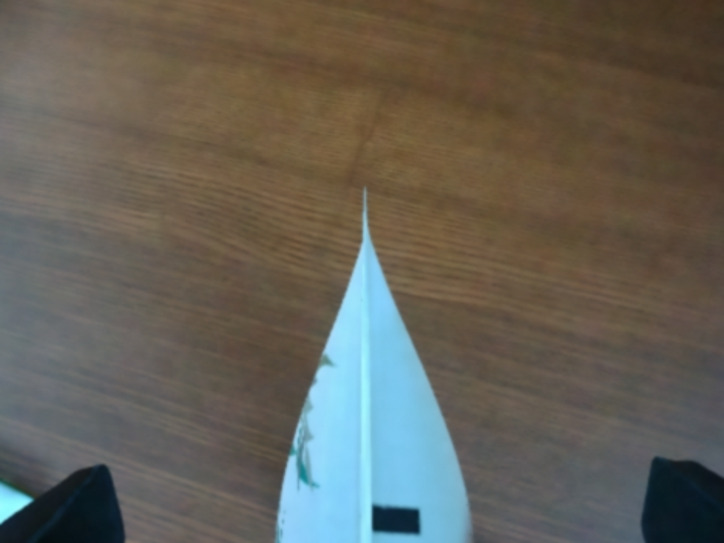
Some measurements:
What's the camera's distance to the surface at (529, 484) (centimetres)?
27.7 cm.
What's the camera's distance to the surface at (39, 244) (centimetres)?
32.5 cm.
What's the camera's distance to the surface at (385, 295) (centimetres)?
9.6 cm.
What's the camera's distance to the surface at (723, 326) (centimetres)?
30.0 cm.
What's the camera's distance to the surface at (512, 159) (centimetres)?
33.5 cm.
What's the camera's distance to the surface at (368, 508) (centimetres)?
7.4 cm.
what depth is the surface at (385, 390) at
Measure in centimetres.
8.9 cm.
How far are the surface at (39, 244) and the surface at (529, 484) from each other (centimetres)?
23.1 cm.
